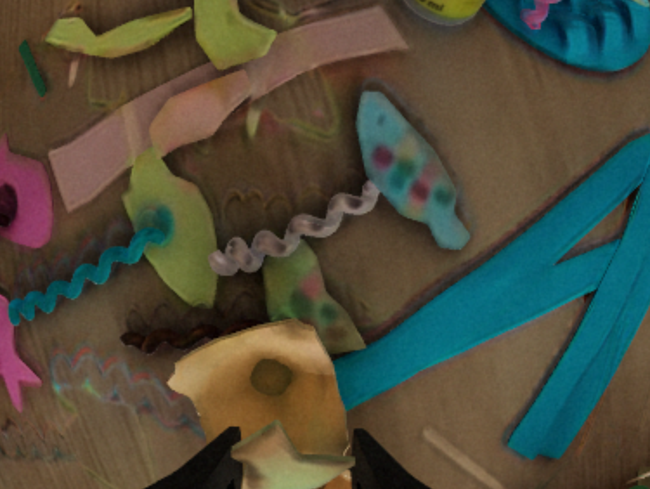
1. I need to know which is nearer the camera, the salmon-pink strip seen at (x=351, y=32) or the pale green scrap seen at (x=279, y=460).
pale green scrap
2. Could you work out the distance between pixel (x=129, y=200) and the salmon-pink strip seen at (x=351, y=32), in cm? Number only.
11.9
3. What's the length of the vector from pixel (x=273, y=280) to the light blue fish seen at (x=383, y=156), in cm? Number only.
6.5
4. In the actual world, the teal strip seen at (x=552, y=293) is how far from the pale green scrap seen at (x=279, y=460), in cm? Number only.
14.2
